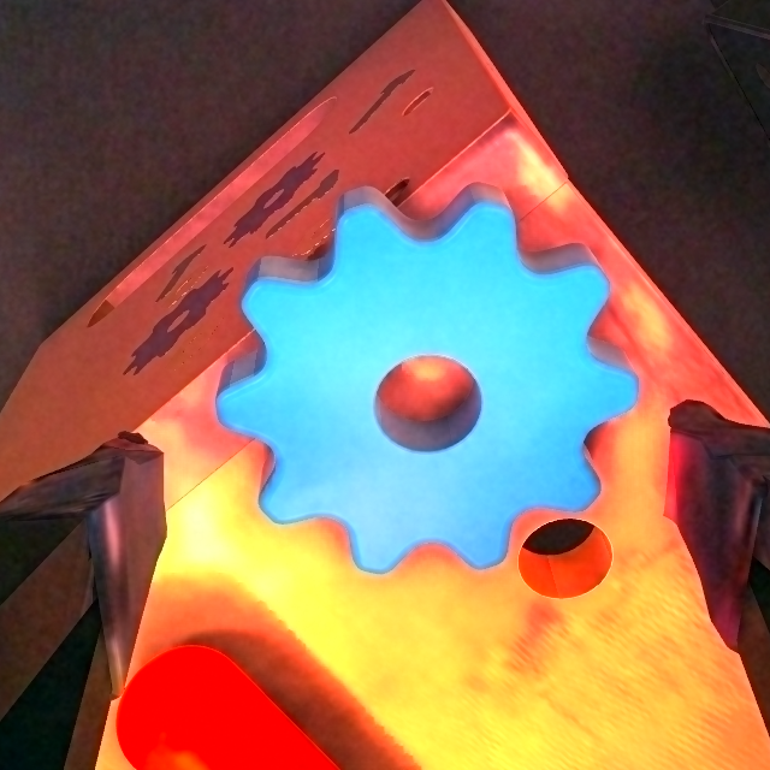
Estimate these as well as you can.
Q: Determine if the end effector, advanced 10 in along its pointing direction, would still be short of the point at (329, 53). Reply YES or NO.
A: NO
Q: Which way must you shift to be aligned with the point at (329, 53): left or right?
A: Left
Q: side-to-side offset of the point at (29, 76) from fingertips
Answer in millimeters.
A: 79 mm to the left
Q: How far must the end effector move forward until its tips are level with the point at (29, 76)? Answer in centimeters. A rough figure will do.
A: 14 cm
